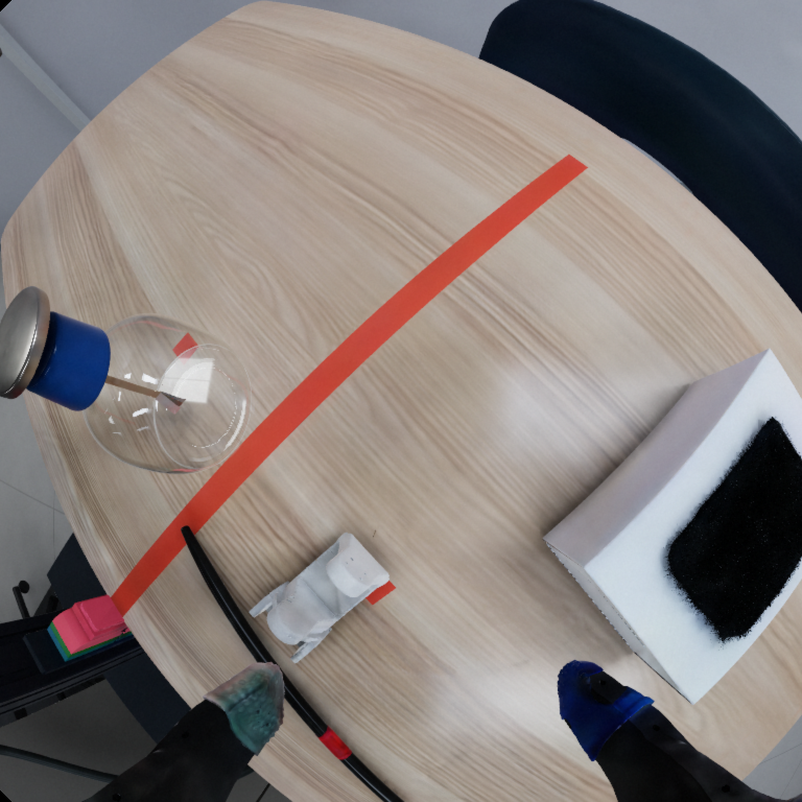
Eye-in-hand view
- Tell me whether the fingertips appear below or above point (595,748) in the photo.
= above
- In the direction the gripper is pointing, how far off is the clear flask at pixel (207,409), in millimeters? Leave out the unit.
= 111
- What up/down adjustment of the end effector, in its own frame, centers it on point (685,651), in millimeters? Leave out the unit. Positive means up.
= -42
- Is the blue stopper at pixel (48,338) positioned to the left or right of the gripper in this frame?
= left
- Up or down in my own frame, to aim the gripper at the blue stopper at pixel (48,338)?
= up
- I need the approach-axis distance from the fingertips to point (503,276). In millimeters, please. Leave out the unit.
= 196
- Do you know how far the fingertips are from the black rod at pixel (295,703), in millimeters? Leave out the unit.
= 176
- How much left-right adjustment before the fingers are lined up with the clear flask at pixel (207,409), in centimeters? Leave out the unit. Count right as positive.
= -11.3
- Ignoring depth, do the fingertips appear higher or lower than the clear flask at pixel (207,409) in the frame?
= lower
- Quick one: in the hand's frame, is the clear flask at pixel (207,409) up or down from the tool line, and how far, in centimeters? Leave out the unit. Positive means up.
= 4.5
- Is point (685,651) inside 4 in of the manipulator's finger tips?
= no
